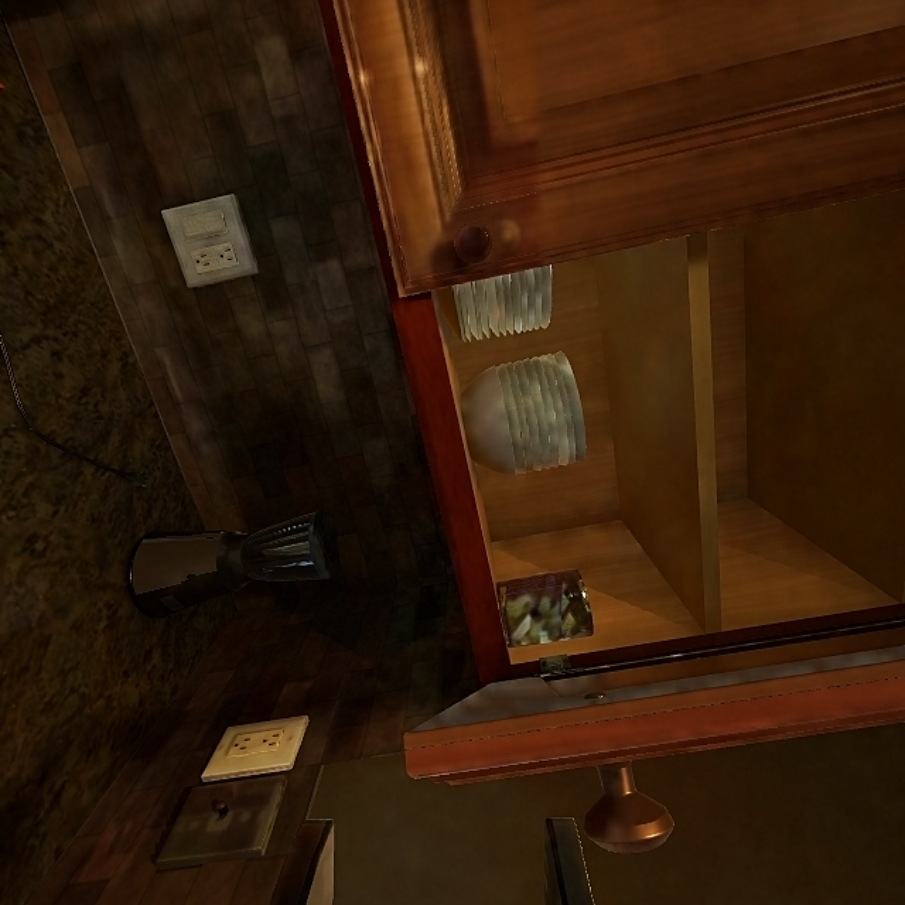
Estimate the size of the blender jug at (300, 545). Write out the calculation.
Real span ≈ 14.2 cm
Edges: (243, 548), (339, 544)
Apparent span = sqrt((339 - 243)^2 + (548 - 544)^2) = 96 px
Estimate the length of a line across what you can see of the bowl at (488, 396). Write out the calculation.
Real span ≈ 13.0 cm
Edges: (476, 376), (495, 471)
Apparent span = sqrt((495 - 476)^2 + (471 - 376)^2) = 97 px
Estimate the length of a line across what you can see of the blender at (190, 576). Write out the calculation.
Real span ≈ 11.8 cm
Edges: (190, 530), (190, 607)
Apparent span = 607 - 530 = 77 px
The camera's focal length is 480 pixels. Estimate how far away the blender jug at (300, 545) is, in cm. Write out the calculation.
Depth = focal length * real span / apparent span = 480 * 14.2 / 96 = 71.0 cm
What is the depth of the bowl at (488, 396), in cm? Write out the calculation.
Depth = focal length * real span / apparent span = 480 * 13.0 / 97 = 64.3 cm
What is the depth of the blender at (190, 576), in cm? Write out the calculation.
Depth = focal length * real span / apparent span = 480 * 11.8 / 77 = 73.6 cm
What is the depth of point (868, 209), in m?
0.515
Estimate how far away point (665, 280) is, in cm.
51.2
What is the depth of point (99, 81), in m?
0.702
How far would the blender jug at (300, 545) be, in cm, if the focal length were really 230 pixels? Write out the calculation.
Depth = focal length * real span / apparent span = 230 * 14.2 / 96 = 34.0 cm
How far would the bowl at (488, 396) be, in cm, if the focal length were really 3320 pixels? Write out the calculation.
Depth = focal length * real span / apparent span = 3320 * 13.0 / 97 = 444.9 cm
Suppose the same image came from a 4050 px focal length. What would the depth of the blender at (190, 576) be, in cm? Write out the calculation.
Depth = focal length * real span / apparent span = 4050 * 11.8 / 77 = 620.6 cm
